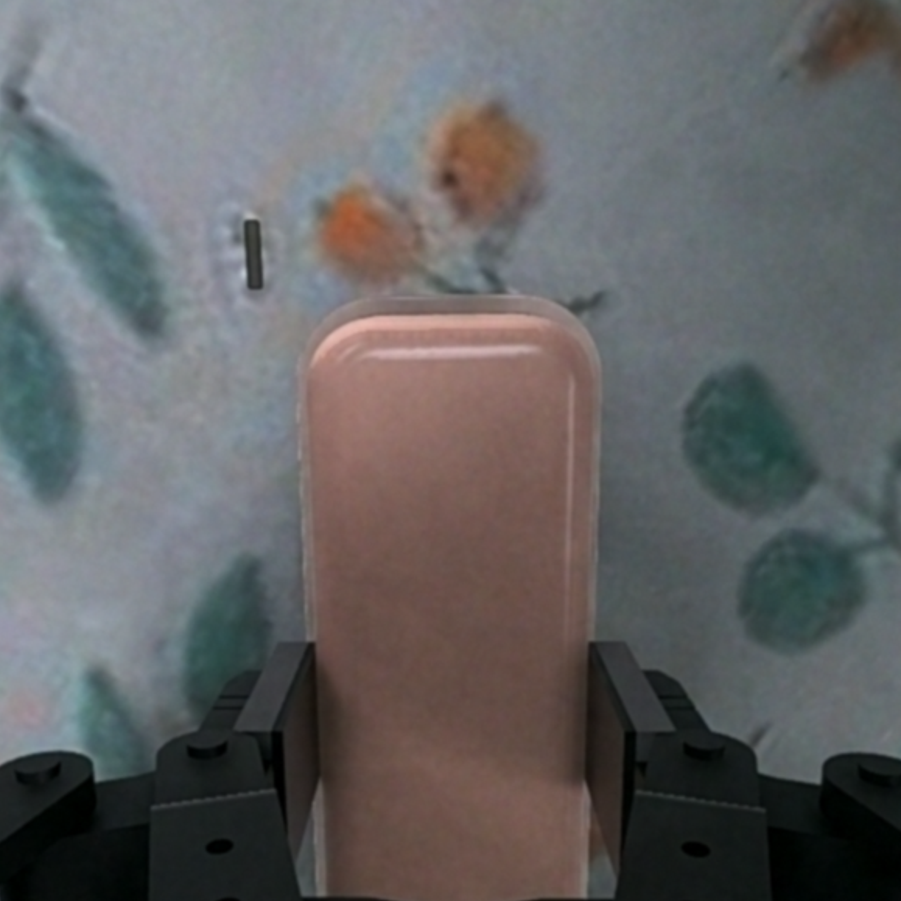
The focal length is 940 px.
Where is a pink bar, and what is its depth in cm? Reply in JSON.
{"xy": [467, 578], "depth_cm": 14.0}
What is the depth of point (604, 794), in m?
0.133
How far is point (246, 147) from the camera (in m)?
0.178
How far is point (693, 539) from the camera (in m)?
0.211
